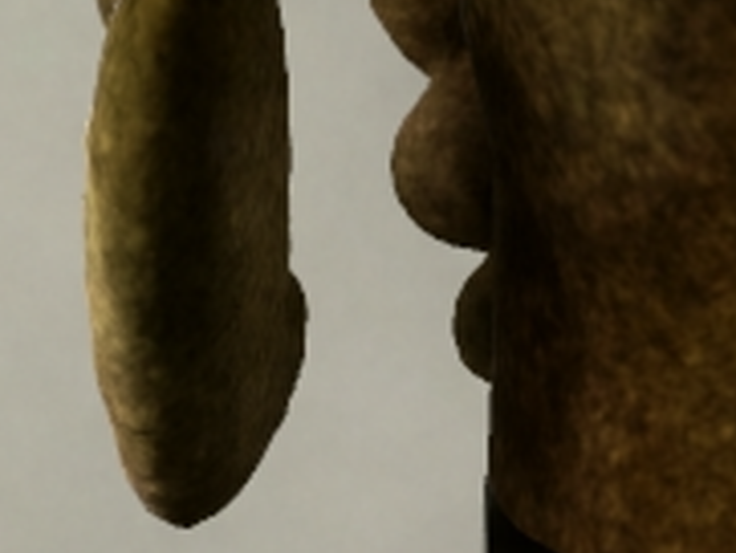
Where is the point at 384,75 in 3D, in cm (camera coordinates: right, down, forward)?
(0.2, -2.5, 22.5)

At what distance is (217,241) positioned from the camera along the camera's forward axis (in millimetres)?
129

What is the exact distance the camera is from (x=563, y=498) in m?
0.147

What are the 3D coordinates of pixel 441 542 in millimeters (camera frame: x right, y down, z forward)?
(10, 35, 242)

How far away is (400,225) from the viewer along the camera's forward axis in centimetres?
23.0

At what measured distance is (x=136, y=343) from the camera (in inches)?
5.06

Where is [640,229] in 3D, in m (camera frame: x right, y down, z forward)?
(0.020, -0.003, 0.136)

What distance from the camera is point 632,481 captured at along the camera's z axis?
14.2cm

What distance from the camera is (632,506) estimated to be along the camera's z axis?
0.143m

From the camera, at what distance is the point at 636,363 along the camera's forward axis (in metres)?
0.140

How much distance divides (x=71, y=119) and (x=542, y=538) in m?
0.103

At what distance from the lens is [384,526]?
0.794 ft

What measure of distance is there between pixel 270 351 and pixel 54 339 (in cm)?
10.0

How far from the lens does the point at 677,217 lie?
0.134 meters
